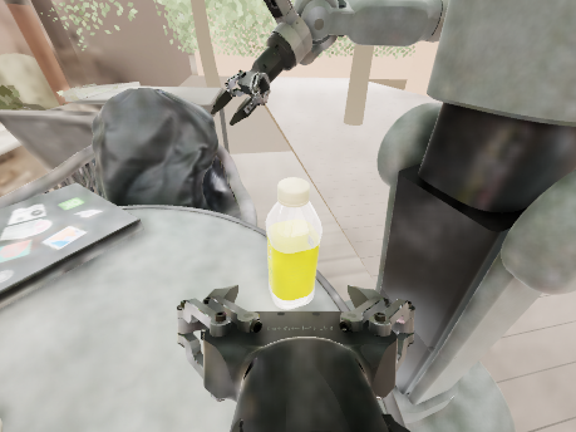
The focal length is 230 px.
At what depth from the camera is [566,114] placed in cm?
17.7

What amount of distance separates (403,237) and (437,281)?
0.082 m

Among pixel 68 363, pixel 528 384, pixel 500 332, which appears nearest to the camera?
pixel 68 363

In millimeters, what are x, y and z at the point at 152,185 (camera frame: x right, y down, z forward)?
(-370, -80, 652)

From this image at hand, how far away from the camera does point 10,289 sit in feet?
1.047

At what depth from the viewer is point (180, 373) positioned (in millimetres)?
254

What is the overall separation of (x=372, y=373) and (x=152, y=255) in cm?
40.9

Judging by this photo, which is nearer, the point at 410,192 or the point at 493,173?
the point at 493,173

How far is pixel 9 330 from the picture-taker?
29.2cm

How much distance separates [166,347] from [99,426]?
80 millimetres

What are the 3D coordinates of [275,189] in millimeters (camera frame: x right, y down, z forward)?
(-111, -232, 2163)

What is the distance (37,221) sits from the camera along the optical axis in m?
0.427

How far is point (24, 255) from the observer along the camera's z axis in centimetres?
36.2

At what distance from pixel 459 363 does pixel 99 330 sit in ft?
1.922

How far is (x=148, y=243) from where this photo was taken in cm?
43.0

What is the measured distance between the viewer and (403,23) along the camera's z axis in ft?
1.562

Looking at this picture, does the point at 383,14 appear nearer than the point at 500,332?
No
